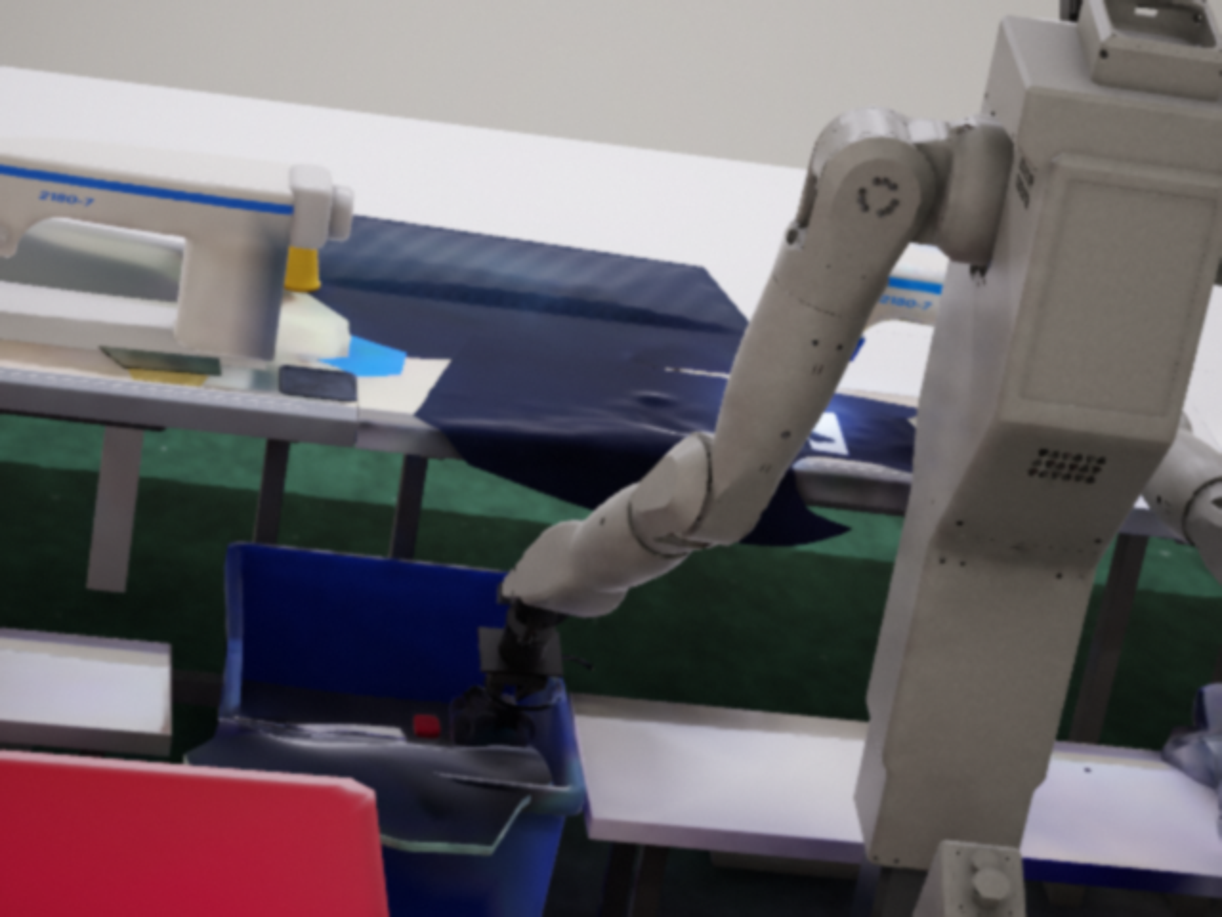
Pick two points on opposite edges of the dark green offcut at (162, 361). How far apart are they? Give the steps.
True size ≈ 14.3 cm
Edge pixels: (108, 356), (221, 367)
Apparent size = √((221 − 108)² + (367 − 356)²) = 114 px
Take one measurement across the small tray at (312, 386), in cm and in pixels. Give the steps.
True size ≈ 10.0 cm
Edge pixels: (278, 378), (356, 388)
Apparent size = √((356 − 278)² + (388 − 378)²) = 79 px
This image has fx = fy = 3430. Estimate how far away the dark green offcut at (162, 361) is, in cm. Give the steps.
Depth = focal length × true size / apparent size = 3430 × 14.3 / 114 = 430.3 cm
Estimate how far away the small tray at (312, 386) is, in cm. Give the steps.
Depth = focal length × true size / apparent size = 3430 × 10.0 / 79 = 434.2 cm
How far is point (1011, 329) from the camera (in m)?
3.368
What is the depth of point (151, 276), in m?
4.600
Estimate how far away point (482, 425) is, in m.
4.340
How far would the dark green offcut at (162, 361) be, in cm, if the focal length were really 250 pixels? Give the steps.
Depth = focal length × true size / apparent size = 250 × 14.3 / 114 = 31.4 cm
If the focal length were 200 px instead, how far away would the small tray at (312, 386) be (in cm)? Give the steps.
Depth = focal length × true size / apparent size = 200 × 10.0 / 79 = 25.3 cm
